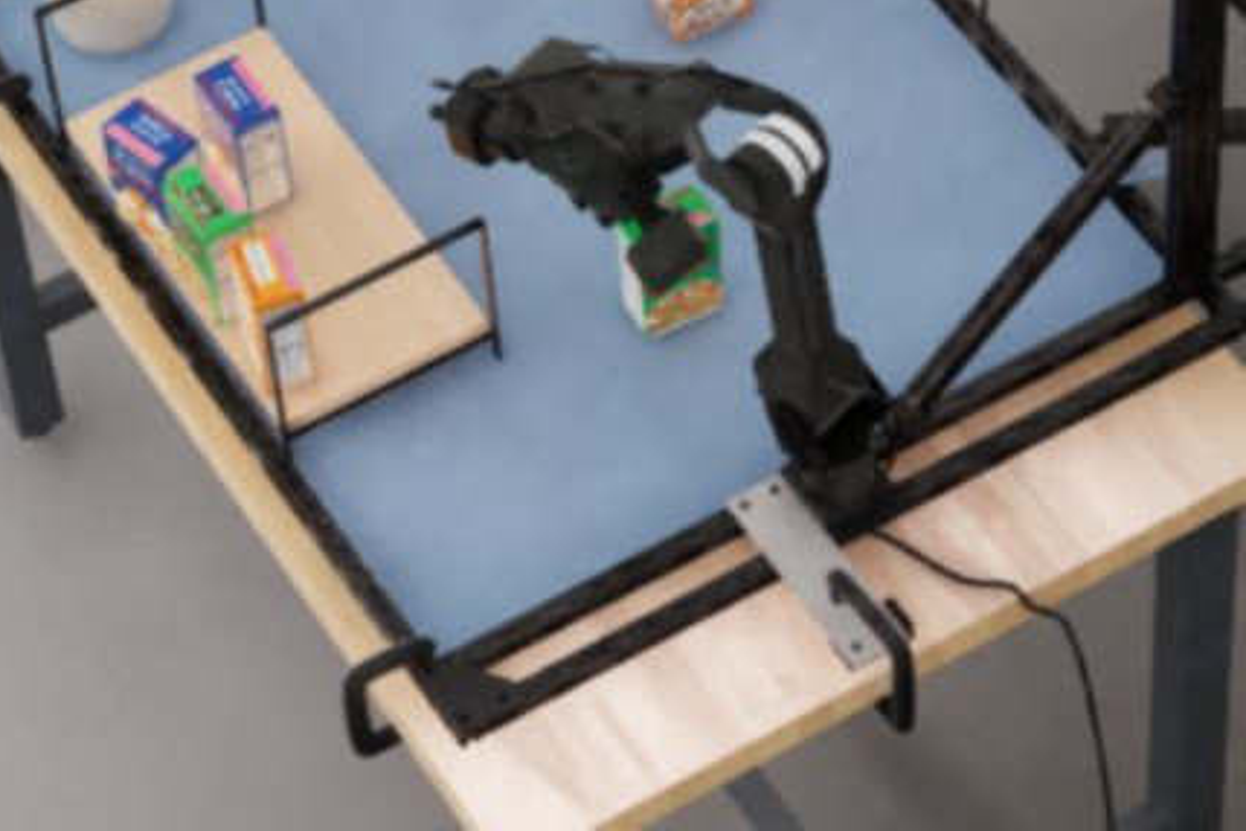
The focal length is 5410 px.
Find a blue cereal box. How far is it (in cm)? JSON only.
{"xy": [242, 143], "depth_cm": 453.0}
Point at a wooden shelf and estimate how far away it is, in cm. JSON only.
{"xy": [381, 265], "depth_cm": 438.6}
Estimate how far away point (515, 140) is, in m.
4.351
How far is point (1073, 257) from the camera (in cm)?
457.2
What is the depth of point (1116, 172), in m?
4.352
